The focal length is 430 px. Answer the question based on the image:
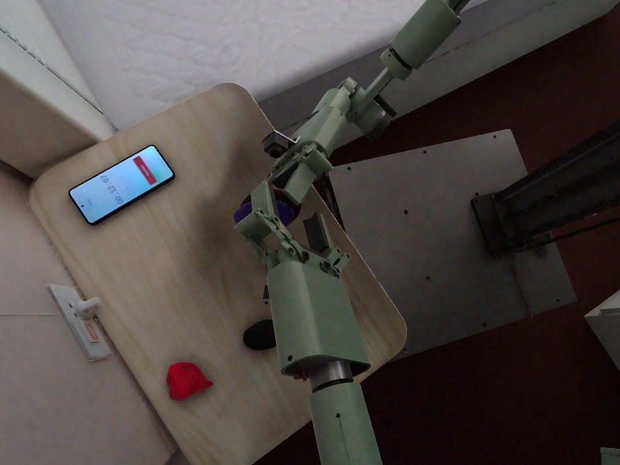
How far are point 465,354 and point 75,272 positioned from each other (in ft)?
3.980

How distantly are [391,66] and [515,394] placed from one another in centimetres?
124.8

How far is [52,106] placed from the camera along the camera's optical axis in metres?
0.651

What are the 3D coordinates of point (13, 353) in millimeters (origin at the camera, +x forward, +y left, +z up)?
(456, 304, -125)

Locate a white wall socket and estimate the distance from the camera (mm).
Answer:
(92, 336), 633 mm

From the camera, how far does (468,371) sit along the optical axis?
4.652 ft

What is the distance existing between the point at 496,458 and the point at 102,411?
51.10 inches

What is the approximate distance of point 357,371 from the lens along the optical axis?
0.402m

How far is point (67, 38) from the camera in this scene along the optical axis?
3.060ft

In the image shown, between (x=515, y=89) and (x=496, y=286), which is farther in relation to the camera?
(x=515, y=89)

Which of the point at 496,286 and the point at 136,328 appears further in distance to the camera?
the point at 496,286

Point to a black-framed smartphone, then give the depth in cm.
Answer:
(144, 176), 75.5 cm

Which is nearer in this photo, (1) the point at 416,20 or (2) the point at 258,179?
(1) the point at 416,20

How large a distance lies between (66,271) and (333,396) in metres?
0.564

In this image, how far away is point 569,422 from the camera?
140.9 centimetres

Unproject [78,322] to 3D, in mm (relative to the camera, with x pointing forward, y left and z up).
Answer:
(622, 326, -127)

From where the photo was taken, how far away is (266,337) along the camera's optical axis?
690mm

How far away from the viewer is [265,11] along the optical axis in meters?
0.997

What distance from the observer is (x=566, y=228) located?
157.8 centimetres
